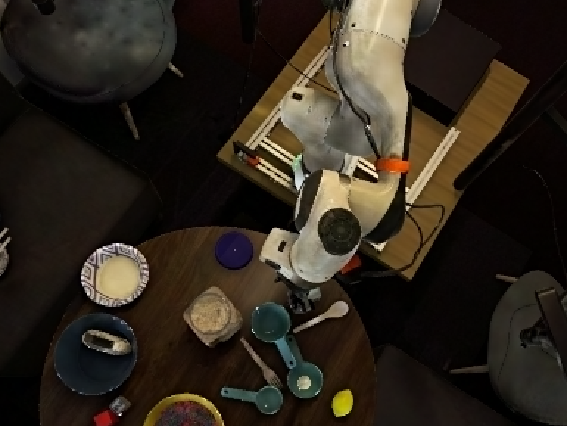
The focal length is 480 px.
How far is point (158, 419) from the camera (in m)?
1.059
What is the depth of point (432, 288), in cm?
234.9
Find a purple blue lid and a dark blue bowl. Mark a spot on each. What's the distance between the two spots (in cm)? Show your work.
Purple blue lid: pixel (226, 248), depth ~ 118.2 cm
Dark blue bowl: pixel (106, 369), depth ~ 110.5 cm
Gap across the image ~ 38.2 cm
Depth gap = 118.2 - 110.5 = 7.7 cm
Distance = sqrt(gap across the image**2 + depth gap**2) = sqrt(38.2**2 + 7.7**2) = 39.0 cm
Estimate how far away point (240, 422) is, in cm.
110.8
